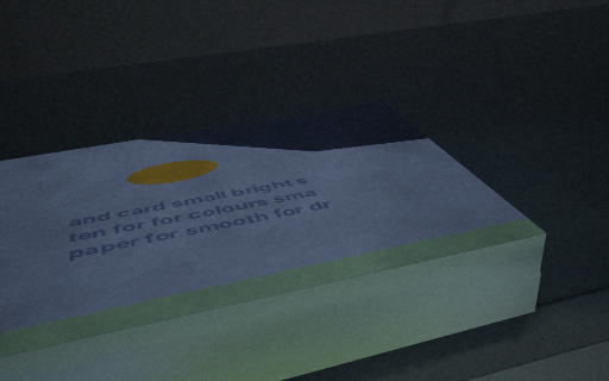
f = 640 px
### how about the point at column 306, row 216, is it farther than 0.1 m from the camera
Yes.

### Does the point at column 81, row 176 appear deeper in the image than the point at column 245, row 325?
Yes.

### What depth would a depth sensor at the camera report for the point at column 276, row 206? Answer in meters.
0.239 m.

### Which is further into the scene, the point at column 390, row 326 or the point at column 86, row 161?
The point at column 86, row 161.

### In this image, is the point at column 209, row 282 over 0.36 m away from the camera?
No.

### need distance the point at column 86, row 161 to the point at column 245, row 325
Answer in meters.
0.127 m.

